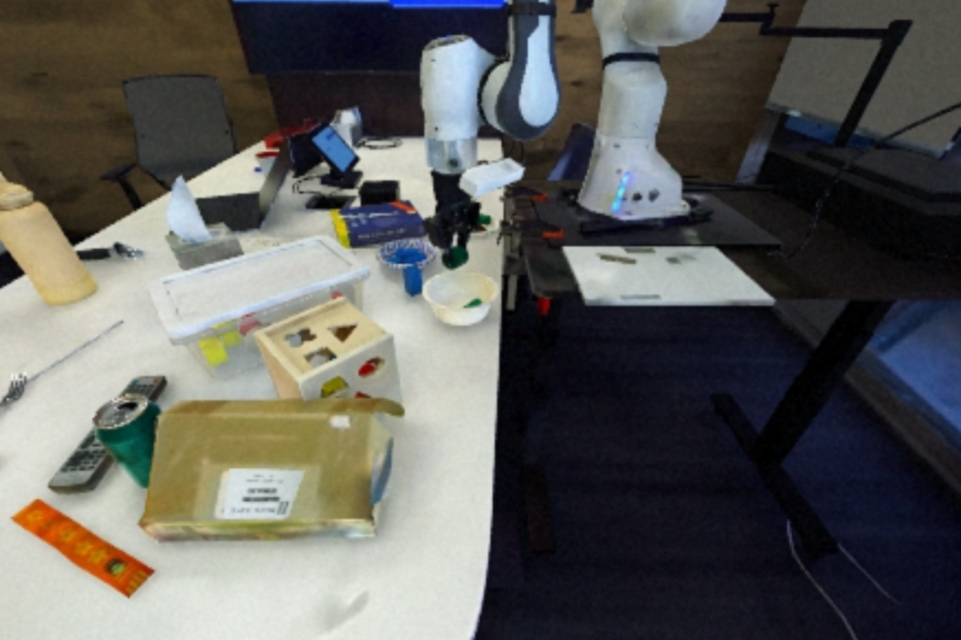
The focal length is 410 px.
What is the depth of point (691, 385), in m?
1.764
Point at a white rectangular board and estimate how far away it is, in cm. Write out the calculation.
Location: (621, 287)
Edges: (571, 276), (747, 276)
Span in pixels = 747 - 571 = 176 px
Physical span ≈ 29.6 cm
Depth = focal length * physical span / span in pixels = 410 * 29.6 / 176 = 69.0 cm
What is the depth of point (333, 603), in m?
0.434
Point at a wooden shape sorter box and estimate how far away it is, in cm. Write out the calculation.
Location: (361, 337)
Edges: (260, 345), (395, 351)
Span in pixels = sqrt((395 - 260)^2 + (351 - 345)^2) = 135 px
Physical span ≈ 18.1 cm
Depth = focal length * physical span / span in pixels = 410 * 18.1 / 135 = 55.0 cm
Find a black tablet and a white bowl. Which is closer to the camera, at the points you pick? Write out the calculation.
Black tablet: pixel (324, 141), depth ≈ 144.2 cm
White bowl: pixel (454, 295), depth ≈ 90.2 cm
Compare the depths: 90.2 < 144.2
Answer: white bowl
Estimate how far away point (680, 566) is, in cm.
117.6
